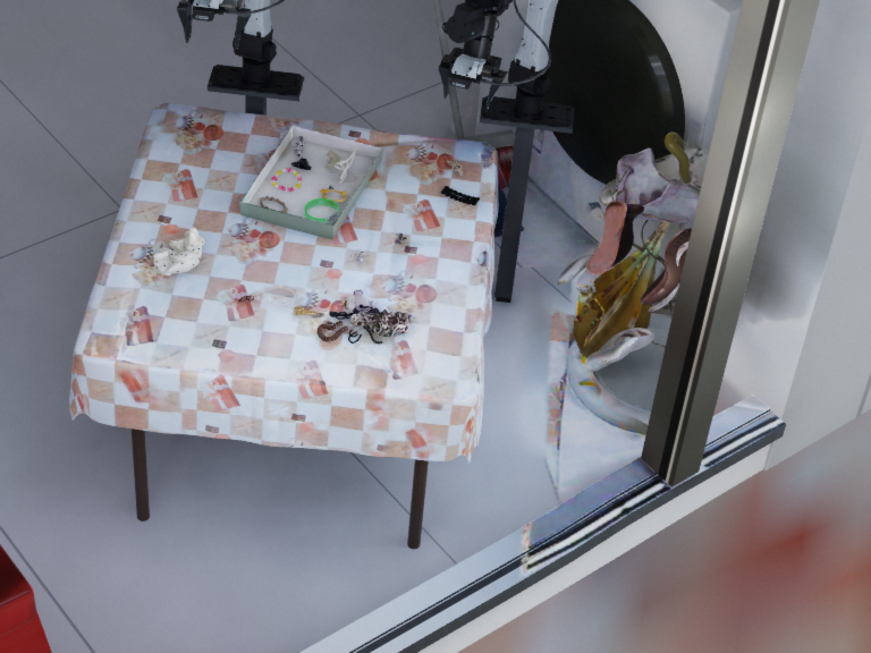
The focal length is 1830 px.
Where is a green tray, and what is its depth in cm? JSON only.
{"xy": [363, 163], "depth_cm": 397.5}
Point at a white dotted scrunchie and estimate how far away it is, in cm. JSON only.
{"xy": [188, 246], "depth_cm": 369.8}
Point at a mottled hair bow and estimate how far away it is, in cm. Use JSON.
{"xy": [380, 321], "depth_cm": 357.9}
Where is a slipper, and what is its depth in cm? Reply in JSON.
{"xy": [608, 254], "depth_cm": 394.8}
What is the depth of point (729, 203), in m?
3.354
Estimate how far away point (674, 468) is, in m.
3.835
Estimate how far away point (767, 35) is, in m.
3.103
